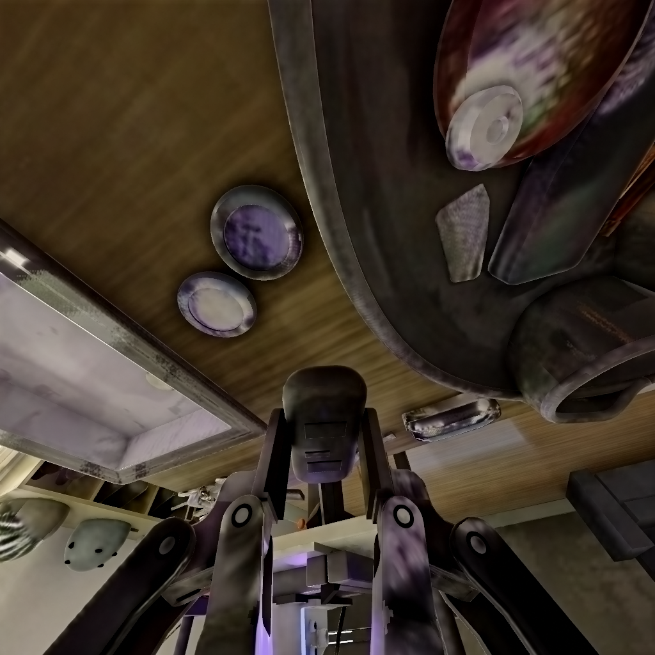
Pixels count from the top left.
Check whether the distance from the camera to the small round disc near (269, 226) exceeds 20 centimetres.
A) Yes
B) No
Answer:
B)
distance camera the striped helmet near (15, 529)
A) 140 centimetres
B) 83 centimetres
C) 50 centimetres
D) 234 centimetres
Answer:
B)
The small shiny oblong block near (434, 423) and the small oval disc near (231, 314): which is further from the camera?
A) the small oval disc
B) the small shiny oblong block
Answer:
B)
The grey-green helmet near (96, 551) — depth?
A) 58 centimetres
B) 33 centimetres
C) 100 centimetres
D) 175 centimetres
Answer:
C)
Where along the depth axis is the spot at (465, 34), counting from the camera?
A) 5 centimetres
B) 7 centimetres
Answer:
A)
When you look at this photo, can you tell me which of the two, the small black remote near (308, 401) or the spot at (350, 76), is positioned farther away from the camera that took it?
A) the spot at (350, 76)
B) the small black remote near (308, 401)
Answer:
B)
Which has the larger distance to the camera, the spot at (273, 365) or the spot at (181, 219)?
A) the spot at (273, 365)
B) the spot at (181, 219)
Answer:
A)
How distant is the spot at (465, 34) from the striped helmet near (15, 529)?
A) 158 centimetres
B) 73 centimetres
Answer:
A)
